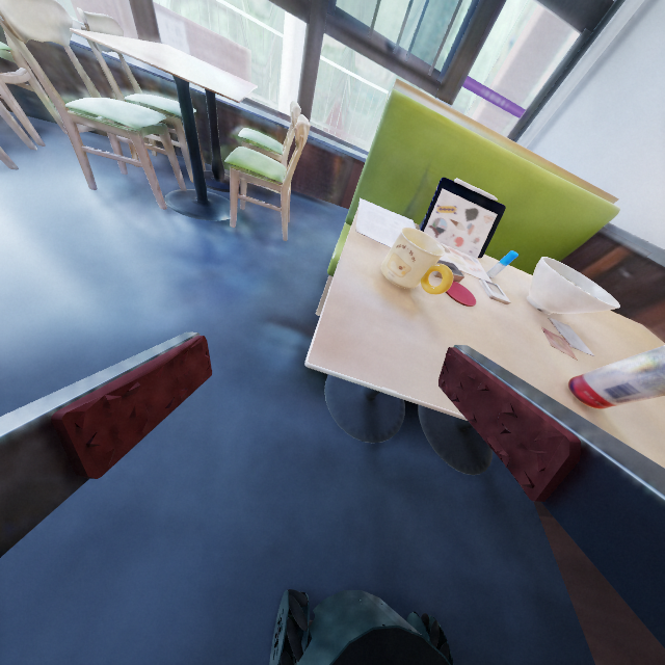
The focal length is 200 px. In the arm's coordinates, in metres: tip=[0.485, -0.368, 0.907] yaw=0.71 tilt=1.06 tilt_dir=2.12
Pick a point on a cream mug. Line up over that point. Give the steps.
Cream mug: at (414, 270)
Going straight down, the gripper lands at: (260, 475)
Gap right in the picture ≈ 0.191 m
Gap up in the picture ≈ 0.304 m
Picture right, in the arm's axes = (cos(yaw), sin(yaw)) = (cos(0.71), sin(0.71)) = (0.758, 0.652)
Picture up, in the arm's axes = (-sin(yaw), cos(yaw)) = (-0.652, 0.758)
Move = gap right × picture right + gap up × picture up = 0.191 × (0.758, 0.652) + 0.304 × (-0.652, 0.758) = (-0.053, 0.355) m
Goal = tip + move = (0.485, -0.368) + (-0.053, 0.355) = (0.432, -0.013) m
Length of the move = √((-0.053)² + 0.355²) = 0.359 m
Lined up before moving (within 0.02 m)? 0.359 ≥ 0.02, so no
